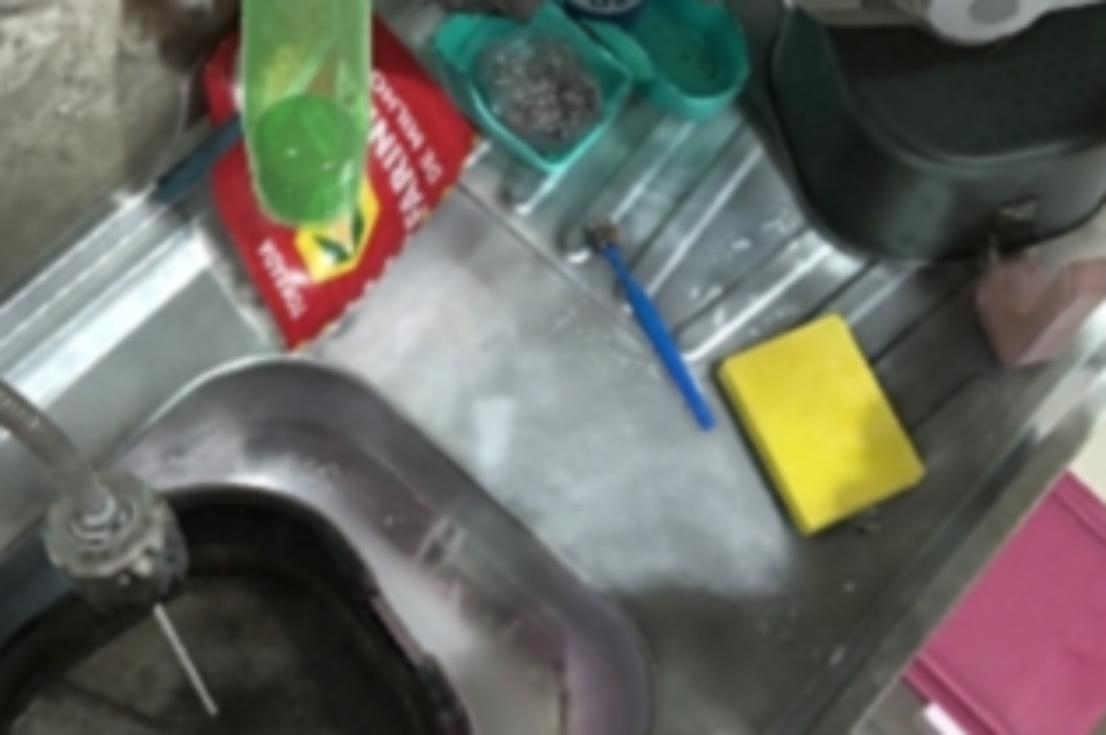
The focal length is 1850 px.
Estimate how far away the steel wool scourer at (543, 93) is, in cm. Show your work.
Real size: about 8.5 cm
Edge pixels: (490, 40), (585, 135)
Size in the image = sqrt((585 - 490)^2 + (135 - 40)^2) = 134 px
Depth = focal length * real size / size in the image = 1850 * 8.5 / 134 = 117.4 cm
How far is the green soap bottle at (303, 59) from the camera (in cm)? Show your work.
Real size: about 6.1 cm
Edge pixels: (242, 59), (370, 59)
Size in the image = 370 - 242 = 128 px
Depth = focal length * real size / size in the image = 1850 * 6.1 / 128 = 88.2 cm
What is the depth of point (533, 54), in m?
1.16
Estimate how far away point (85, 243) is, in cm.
108.8
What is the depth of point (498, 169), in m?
1.19
